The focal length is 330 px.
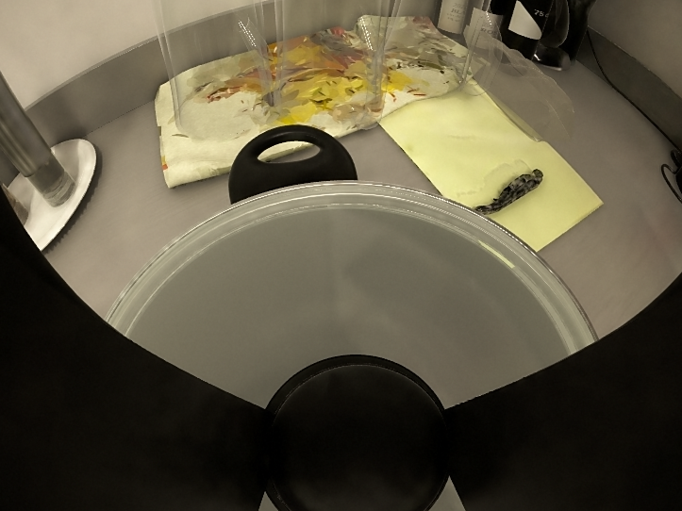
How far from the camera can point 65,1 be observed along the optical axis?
22.9cm

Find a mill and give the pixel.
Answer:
[59,183]

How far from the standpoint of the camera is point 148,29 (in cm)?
34.1

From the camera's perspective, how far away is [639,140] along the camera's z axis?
414 millimetres

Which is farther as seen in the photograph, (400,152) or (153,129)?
(153,129)

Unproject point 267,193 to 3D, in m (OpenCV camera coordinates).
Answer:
(-0.037, -0.031, 0.160)

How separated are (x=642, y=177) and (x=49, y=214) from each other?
87.3cm

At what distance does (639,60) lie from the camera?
0.422 metres

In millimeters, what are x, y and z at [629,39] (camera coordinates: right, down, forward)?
(643, -480, 413)

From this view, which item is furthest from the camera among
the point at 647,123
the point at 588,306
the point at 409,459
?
the point at 647,123

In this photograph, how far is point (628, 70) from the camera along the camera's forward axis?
17.72 inches

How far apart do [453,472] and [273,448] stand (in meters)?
0.043

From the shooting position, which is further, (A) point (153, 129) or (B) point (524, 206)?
(A) point (153, 129)

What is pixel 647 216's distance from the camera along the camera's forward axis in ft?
1.053

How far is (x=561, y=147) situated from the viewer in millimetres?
375

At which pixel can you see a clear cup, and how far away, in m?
[224, 65], 0.278 m

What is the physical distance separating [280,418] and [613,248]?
0.404 metres

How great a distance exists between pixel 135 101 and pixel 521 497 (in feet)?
1.904

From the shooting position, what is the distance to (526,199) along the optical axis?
1.050 feet
